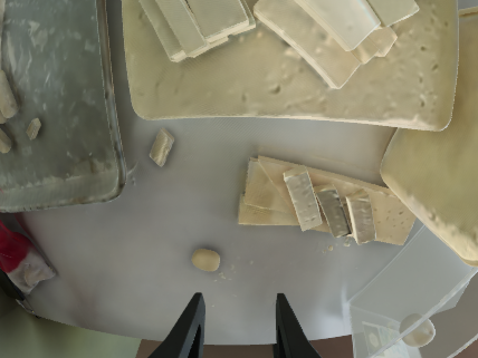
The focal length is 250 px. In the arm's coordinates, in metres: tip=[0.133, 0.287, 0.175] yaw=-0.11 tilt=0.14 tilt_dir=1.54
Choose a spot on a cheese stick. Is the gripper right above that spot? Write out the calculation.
Cheese stick: pixel (185, 22)
Where the gripper would land: (246, 197)
Gap right in the picture ~ -0.018 m
Gap up in the picture ~ 0.121 m
Picture right, in the arm's axes = (cos(yaw), sin(yaw)) = (cos(-0.11), sin(-0.11)) = (0.994, -0.110)
Picture up, in the arm's axes = (-sin(yaw), cos(yaw)) = (0.110, 0.994)
Move = gap right * picture right + gap up * picture up = -0.018 * (0.994, -0.110) + 0.121 * (0.110, 0.994) = (-0.005, 0.122) m
Target = tip + move = (0.133, 0.287) + (-0.005, 0.122) = (0.128, 0.409) m
Length of the move = sqrt((-0.005)**2 + 0.122**2) = 0.122 m
Lined up (within 0.02 m)? 0.122 >= 0.02, so no
